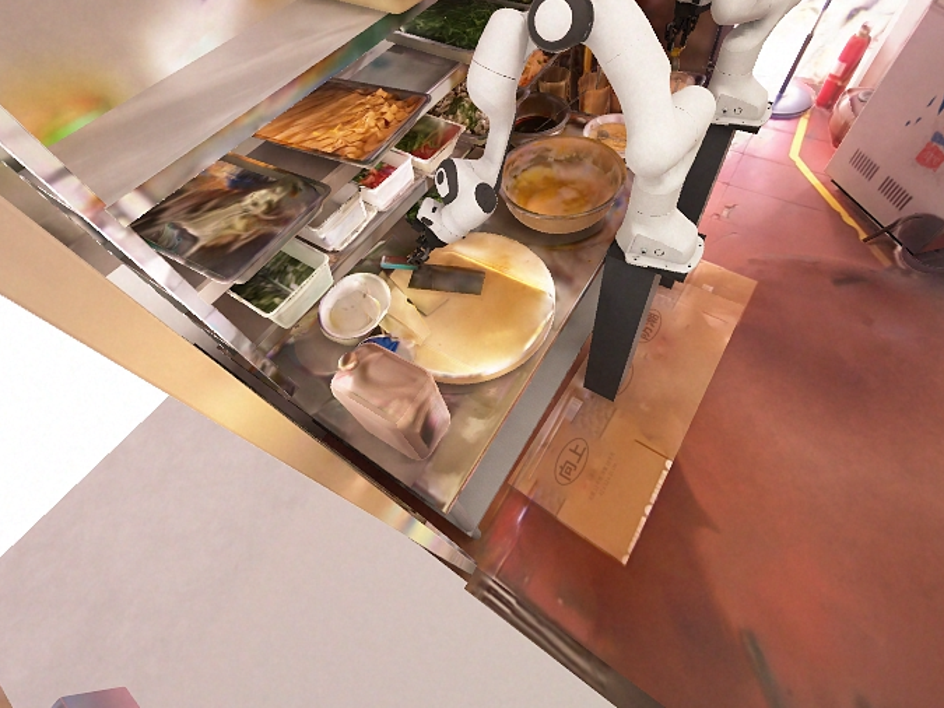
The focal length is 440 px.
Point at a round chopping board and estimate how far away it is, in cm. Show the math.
Location: (504, 335)
Edges: (423, 321), (553, 286)
Apparent size = sqrt((553 - 423)^2 + (321 - 286)^2) = 135 px
Actual size ≈ 37.2 cm
Distance = focal length * actual size / apparent size = 440 * 37.2 / 135 = 121.2 cm
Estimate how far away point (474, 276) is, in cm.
128.2
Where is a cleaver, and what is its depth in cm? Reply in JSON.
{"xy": [439, 277], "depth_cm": 129.1}
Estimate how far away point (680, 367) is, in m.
1.948
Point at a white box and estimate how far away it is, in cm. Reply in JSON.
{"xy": [318, 287], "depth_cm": 105.3}
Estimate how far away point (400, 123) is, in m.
1.013
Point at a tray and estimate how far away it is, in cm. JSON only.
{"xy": [244, 277], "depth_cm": 82.9}
